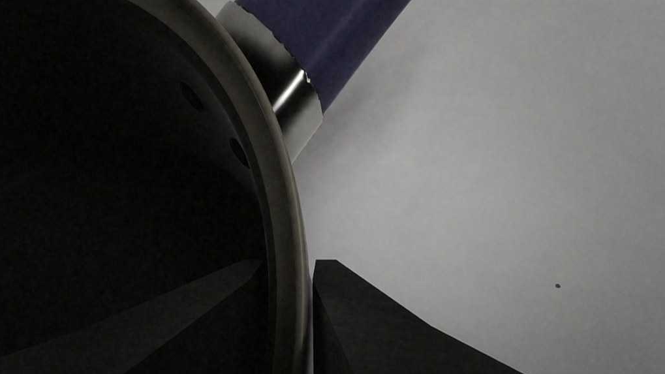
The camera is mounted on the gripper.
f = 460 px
Prompt: Checking: how far is point 539,151 from my camera right now? [centimetres] Leave out the unit.
Response: 24.0

Prompt: What distance is there between point 393,291 and point 6,185? [centimetres] Leave out the unit.
Response: 16.5

Prompt: Compute the depth of point 222,257 in camera coordinates. [centimetres] Leave out the unit.
Response: 15.6

Prompt: Measure how much further back point 393,291 is relative to point 174,142. [centimetres] Leave out the unit.
Response: 5.5

